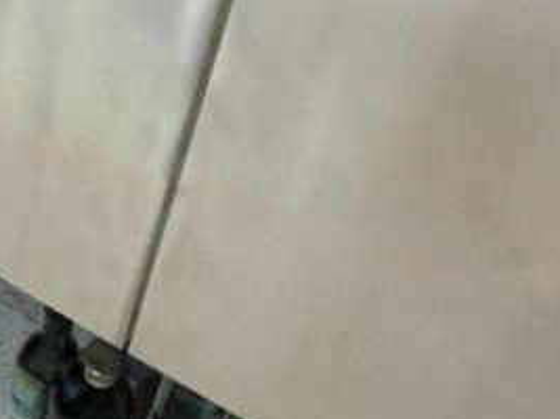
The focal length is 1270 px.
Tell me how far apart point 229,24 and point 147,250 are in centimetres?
19.3

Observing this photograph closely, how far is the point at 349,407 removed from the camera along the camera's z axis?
0.771m

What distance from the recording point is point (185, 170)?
2.268 ft

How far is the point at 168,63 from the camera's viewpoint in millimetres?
639

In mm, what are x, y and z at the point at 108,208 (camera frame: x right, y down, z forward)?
(-98, 0, 744)

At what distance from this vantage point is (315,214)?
2.186 ft

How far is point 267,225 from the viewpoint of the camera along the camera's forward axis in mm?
690

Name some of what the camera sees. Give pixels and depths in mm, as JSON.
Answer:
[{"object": "dark bottle", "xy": [101, 415], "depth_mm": 1237}]

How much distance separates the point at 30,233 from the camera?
800 millimetres

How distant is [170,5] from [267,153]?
91 millimetres

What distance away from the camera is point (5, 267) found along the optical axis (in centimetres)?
84.0

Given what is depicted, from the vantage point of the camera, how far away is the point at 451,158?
59.5 centimetres

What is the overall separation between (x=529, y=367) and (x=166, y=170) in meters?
0.222

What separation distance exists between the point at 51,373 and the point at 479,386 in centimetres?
69.4

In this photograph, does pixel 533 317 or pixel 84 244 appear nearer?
pixel 533 317

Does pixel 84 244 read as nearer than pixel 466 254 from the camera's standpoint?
No

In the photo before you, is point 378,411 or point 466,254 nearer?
point 466,254

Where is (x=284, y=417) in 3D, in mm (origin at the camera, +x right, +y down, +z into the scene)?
(3, 133, 811)
